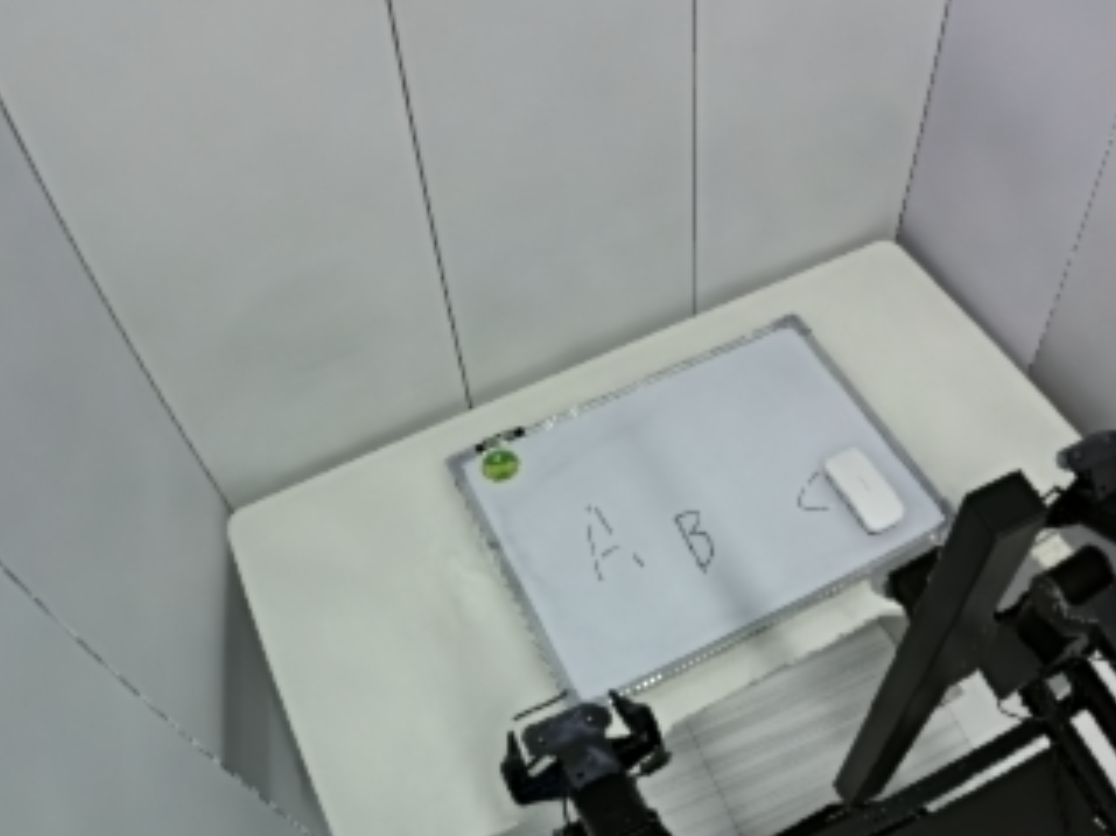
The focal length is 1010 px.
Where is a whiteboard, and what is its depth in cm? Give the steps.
Location: (578, 526)
Opposite edges: (511, 591), (874, 412)
Apparent span = √((874 − 511)² + (591 − 412)²) = 405 px
Real span ≈ 58.5 cm
Depth = focal length × real span ÷ apparent span = 1010 × 58.5 ÷ 405 = 145.9 cm
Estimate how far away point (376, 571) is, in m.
1.343
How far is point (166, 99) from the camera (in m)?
0.931
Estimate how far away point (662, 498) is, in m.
1.383
